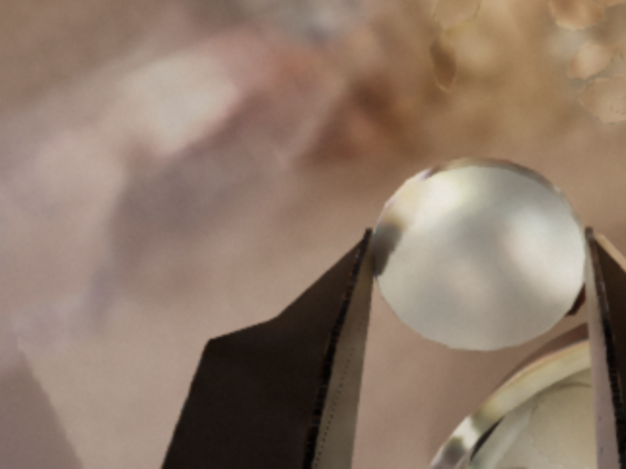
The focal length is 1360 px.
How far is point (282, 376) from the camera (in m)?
0.117
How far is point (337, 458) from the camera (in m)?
0.124
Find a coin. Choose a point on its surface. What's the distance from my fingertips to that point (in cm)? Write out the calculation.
Where the fingertips would meet: at (479, 246), depth ≈ 15.8 cm
Coin: at (481, 283), depth ≈ 15.7 cm
Ahead = object depth - fingertip depth = 15.7 - 15.8 = -0.1 cm
Right of the fingertips ≈ 0.0 cm
Down from the fingertips ≈ 0.4 cm
Distance = √(ahead² + right² + down²) = √((-0.1)² + 0.0² + 0.4²) = 0.4 cm
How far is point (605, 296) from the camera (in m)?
0.134
